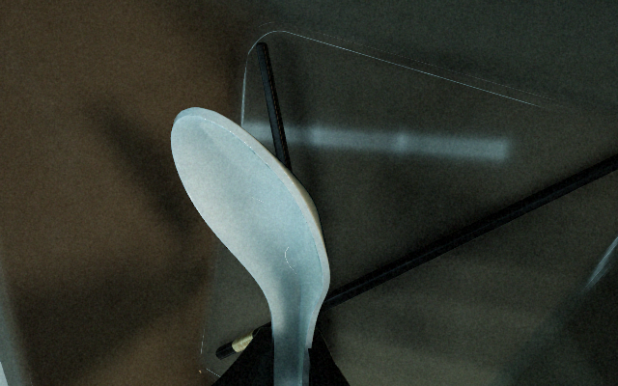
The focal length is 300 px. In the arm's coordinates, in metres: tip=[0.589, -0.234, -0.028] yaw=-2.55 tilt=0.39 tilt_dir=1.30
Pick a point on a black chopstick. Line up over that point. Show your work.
Black chopstick: at (499, 215)
Where the gripper would land: (322, 283)
Gap right in the image ≈ 0.072 m
Gap up in the image ≈ 0.054 m
Image right, in the arm's axes = (cos(yaw), sin(yaw)) = (cos(-2.55), sin(-2.55)) = (-0.830, -0.558)
Image up, in the arm's axes = (-sin(yaw), cos(yaw)) = (0.558, -0.830)
Move = gap right × image right + gap up × image up = 0.072 × (-0.830, -0.558) + 0.054 × (0.558, -0.830) = (-0.030, -0.085) m
Goal = tip + move = (0.589, -0.234) + (-0.030, -0.085) = (0.559, -0.319) m
Distance to move = √((-0.030)² + (-0.085)²) = 0.090 m
Already lined up (within 0.02 m)? 0.090 ≥ 0.02, so no
